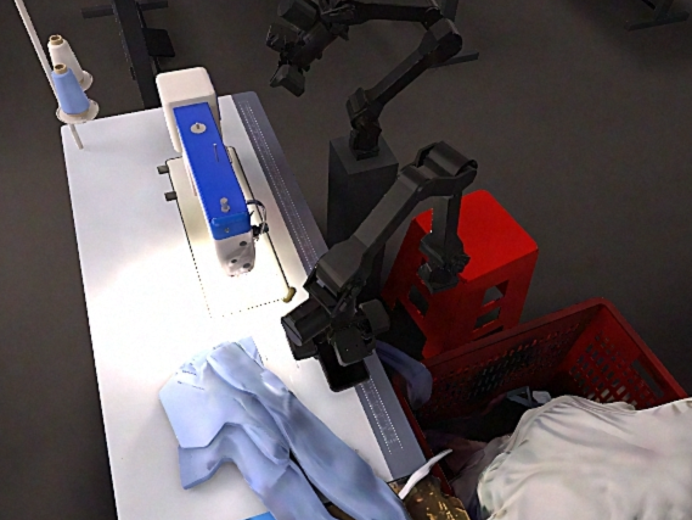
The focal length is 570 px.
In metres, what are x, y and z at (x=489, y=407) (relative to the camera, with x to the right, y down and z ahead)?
(0.408, 0.418, 1.602)

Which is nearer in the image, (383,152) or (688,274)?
(383,152)

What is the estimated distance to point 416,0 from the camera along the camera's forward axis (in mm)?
1203

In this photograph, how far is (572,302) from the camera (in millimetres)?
2149

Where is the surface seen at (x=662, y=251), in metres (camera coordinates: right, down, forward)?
(1.305, -0.035, 2.327)

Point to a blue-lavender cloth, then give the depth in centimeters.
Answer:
[421,385], 133.0 centimeters

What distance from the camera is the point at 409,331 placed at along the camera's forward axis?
203.8cm

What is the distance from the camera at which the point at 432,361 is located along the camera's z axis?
1.321m

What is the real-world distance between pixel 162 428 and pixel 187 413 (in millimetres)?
56

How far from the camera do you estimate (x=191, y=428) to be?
0.998 meters

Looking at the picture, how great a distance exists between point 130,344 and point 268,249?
1.148ft

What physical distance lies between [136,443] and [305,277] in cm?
46.6

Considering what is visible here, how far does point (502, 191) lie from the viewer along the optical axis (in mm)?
2494

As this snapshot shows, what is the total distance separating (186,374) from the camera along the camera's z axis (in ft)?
3.516

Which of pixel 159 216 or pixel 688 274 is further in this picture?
pixel 688 274

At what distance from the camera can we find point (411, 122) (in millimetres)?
2751

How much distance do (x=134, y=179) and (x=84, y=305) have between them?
0.848 metres

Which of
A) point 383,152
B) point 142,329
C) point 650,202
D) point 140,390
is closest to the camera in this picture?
point 140,390

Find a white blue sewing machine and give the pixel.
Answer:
[235,218]
